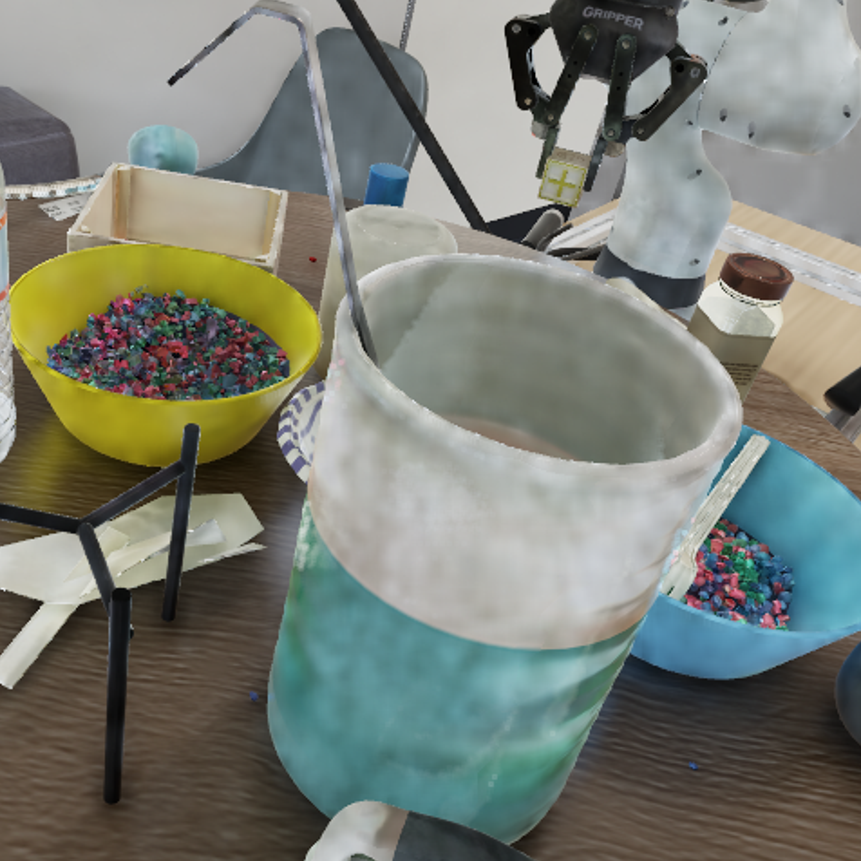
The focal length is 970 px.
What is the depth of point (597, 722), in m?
0.443
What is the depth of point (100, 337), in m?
0.594
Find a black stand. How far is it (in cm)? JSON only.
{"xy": [82, 529], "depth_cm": 35.5}
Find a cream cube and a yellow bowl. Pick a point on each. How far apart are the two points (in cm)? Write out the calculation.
Cream cube: at (558, 181), depth ≈ 68.8 cm
Yellow bowl: at (118, 333), depth ≈ 59.7 cm
Offset in the image plane ≈ 31.6 cm
Depth offset = 68.8 - 59.7 = 9.1 cm
Distance = √(offset in the image plane² + depth offset²) = √(31.6² + 9.1²) = 32.9 cm
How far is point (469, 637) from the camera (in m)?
0.300
